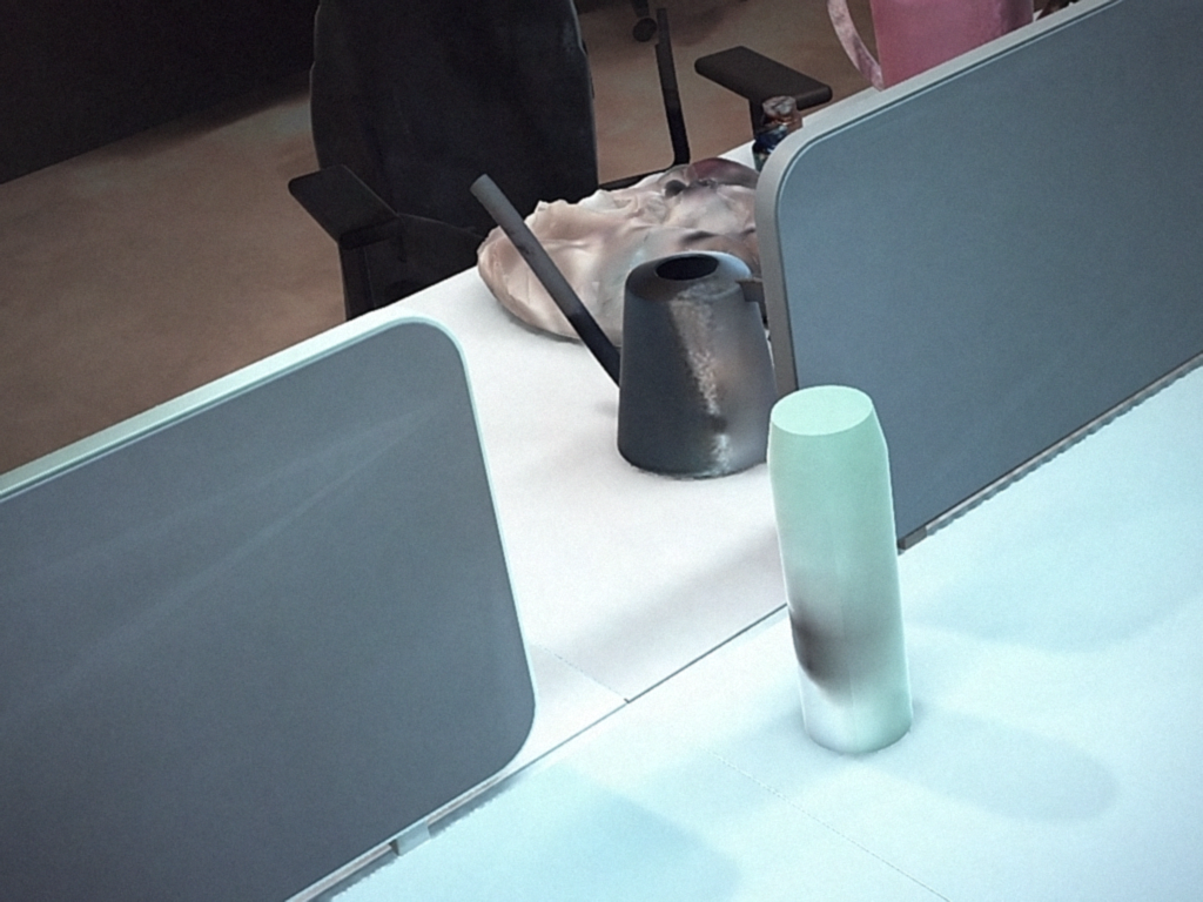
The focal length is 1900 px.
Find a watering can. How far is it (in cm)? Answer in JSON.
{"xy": [708, 335], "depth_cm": 148.5}
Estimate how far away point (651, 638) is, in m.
1.352
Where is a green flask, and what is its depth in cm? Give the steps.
Location: (835, 684)
Endpoints: (783, 575), (898, 564)
Size in the image = √((898 - 783)² + (575 - 564)²) = 116 px
True size ≈ 7.0 cm
Distance = focal length × true size / size in the image = 1900 × 7.0 / 116 = 114.7 cm
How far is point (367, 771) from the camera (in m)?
1.152
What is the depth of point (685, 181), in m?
1.966
